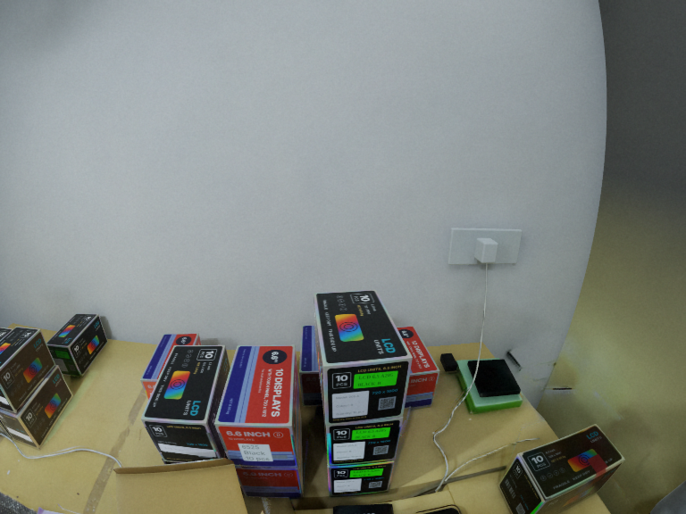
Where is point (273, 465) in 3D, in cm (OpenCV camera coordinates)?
(-9.4, 28.4, 36.6)

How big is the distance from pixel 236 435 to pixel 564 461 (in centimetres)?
47.2

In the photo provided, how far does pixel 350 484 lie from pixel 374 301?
0.945ft

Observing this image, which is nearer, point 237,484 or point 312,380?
point 237,484

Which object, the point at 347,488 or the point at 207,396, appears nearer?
the point at 207,396

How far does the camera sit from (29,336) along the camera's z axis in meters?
0.424

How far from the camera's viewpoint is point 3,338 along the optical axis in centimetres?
39.5

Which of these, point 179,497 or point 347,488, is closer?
point 179,497

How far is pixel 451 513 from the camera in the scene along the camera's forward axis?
354 mm

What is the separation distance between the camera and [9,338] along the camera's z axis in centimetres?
40.1

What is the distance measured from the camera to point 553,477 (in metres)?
0.309

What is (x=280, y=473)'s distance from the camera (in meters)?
0.373

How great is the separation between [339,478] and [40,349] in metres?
0.657

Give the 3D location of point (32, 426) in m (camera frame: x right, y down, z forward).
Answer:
(-0.621, 0.338, 0.357)

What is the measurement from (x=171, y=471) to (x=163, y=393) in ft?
0.358

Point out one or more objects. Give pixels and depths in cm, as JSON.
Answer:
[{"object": "black box", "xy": [380, 380], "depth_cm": 32.9}, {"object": "red-blue box", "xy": [253, 435], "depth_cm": 34.1}, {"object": "green box", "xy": [492, 404], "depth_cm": 56.1}, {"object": "product box", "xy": [552, 481], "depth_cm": 30.4}]

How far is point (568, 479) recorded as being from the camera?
0.298 metres

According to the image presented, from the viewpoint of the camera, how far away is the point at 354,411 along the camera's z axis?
340 millimetres
